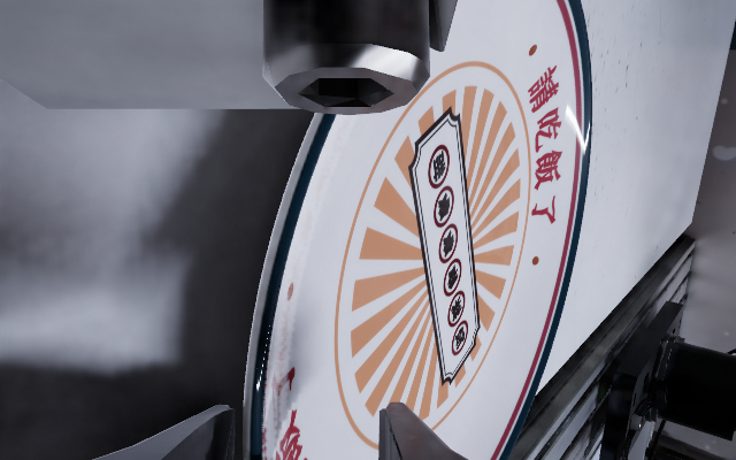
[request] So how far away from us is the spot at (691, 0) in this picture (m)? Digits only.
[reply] 0.444
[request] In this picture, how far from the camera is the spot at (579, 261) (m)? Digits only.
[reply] 0.338
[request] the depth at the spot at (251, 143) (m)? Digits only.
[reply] 0.120
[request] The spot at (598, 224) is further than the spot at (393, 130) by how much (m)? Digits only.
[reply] 0.208
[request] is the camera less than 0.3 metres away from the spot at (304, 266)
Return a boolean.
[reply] true
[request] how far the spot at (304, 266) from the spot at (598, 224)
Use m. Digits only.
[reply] 0.267
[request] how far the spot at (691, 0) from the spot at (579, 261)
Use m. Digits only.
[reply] 0.228
